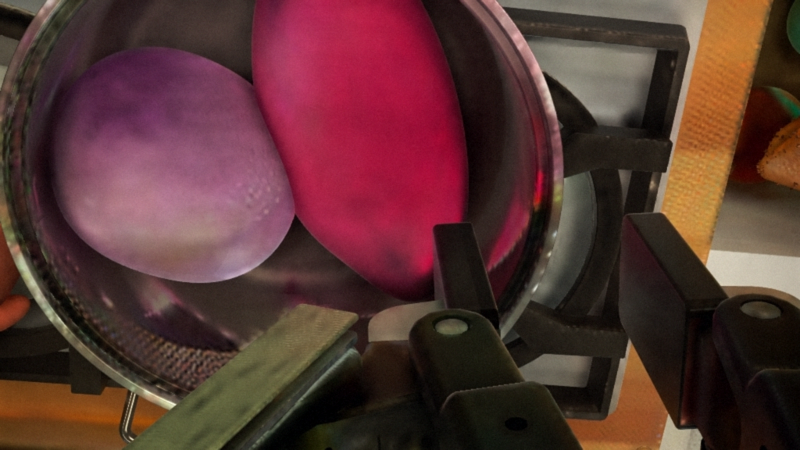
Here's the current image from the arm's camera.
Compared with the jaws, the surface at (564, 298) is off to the right.
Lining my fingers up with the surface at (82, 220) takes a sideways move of 4 inches left.
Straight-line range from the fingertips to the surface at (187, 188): 4 inches.
